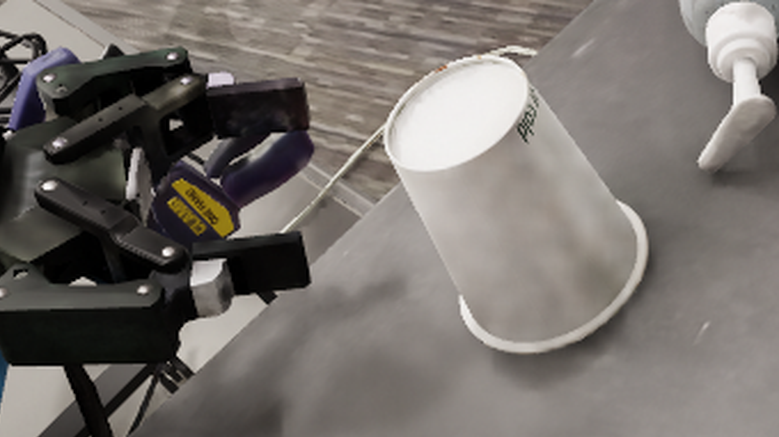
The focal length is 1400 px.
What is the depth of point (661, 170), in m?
0.570
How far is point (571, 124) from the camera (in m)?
0.610
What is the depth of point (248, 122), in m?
0.548
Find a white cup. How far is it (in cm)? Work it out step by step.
Pixel: (523, 289)
Endpoints: (449, 64), (585, 336)
Size in the image = sqrt((585 - 449)**2 + (336 - 64)**2) = 304 px
Real size ~ 11.3 cm
Depth = focal length * real size / size in the image = 1400 * 11.3 / 304 = 52.0 cm
